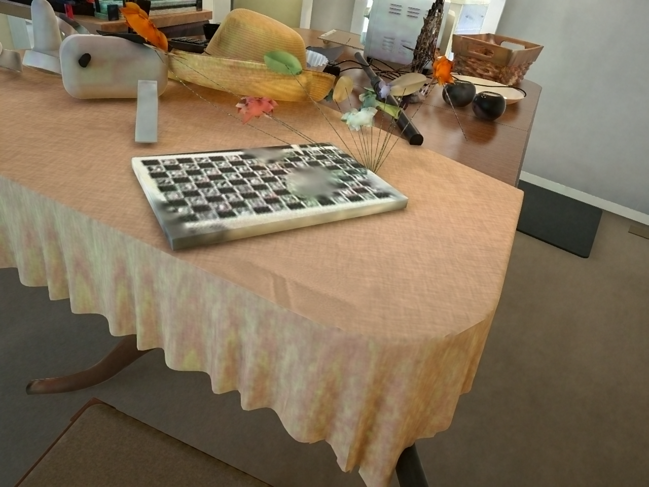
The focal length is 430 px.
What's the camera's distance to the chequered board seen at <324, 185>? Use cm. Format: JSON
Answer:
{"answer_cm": 53.4}
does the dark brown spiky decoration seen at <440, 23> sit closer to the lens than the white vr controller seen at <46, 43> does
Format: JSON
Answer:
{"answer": false}
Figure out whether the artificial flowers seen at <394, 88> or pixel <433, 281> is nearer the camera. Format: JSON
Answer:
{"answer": "pixel <433, 281>"}
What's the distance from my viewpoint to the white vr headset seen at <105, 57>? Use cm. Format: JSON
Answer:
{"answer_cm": 67.4}
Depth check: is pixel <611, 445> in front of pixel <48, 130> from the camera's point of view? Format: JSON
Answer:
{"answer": false}
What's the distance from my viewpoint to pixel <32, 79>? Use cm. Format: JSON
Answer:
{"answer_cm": 75.0}
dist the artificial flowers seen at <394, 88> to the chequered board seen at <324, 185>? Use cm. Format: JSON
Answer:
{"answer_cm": 25.7}
